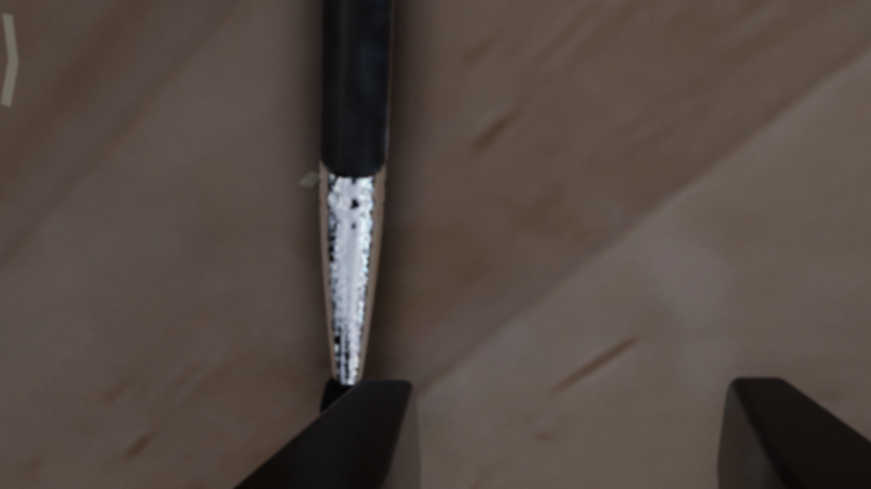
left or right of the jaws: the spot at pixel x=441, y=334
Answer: Relative to the end effector, the spot at pixel x=441, y=334 falls on the left.
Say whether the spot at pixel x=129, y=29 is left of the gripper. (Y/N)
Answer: Y
